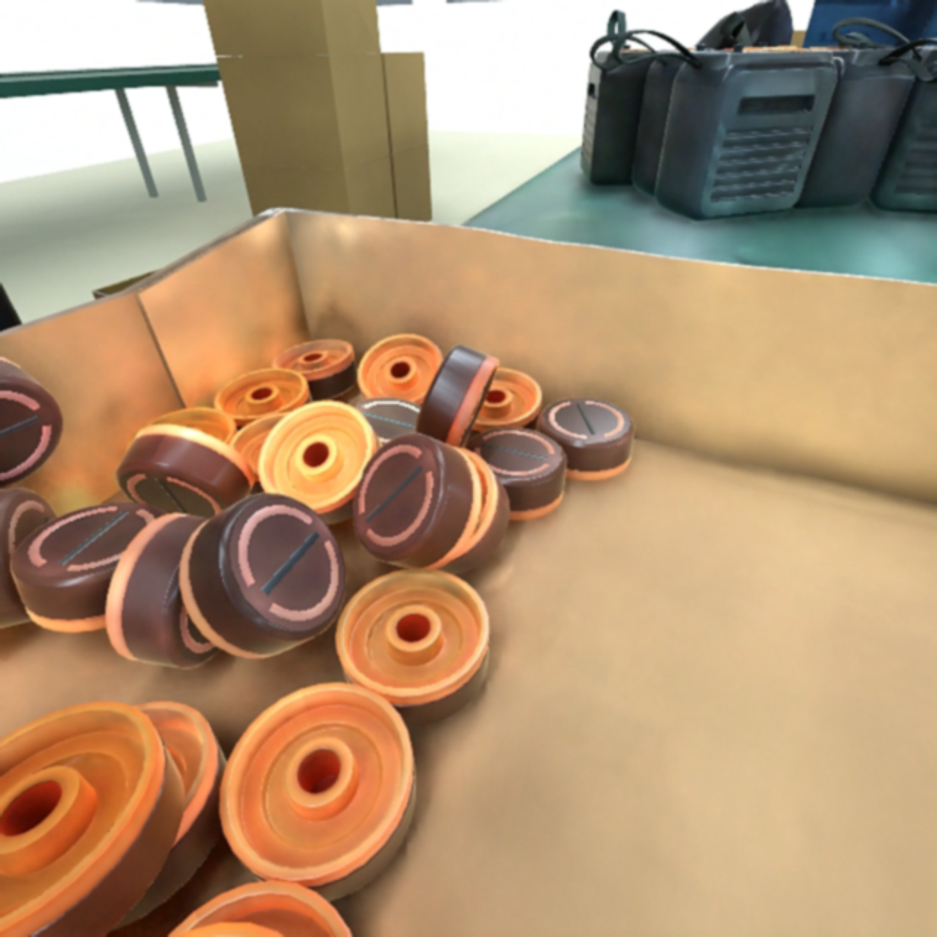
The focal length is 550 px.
> How wide is the knob at x=297, y=819 where the fingers would close on it in mm?
28 mm
> Compare the depth of the speaker at x=741, y=125 and the short orange cylinder at x=295, y=379. Which is farther?
the speaker
> need distance the knob at x=297, y=819 to the short orange cylinder at x=295, y=379
Measure in mm.
123 mm
> Tell me the distance from the camera to the knob at x=297, y=819. Measure in mm.
78 mm
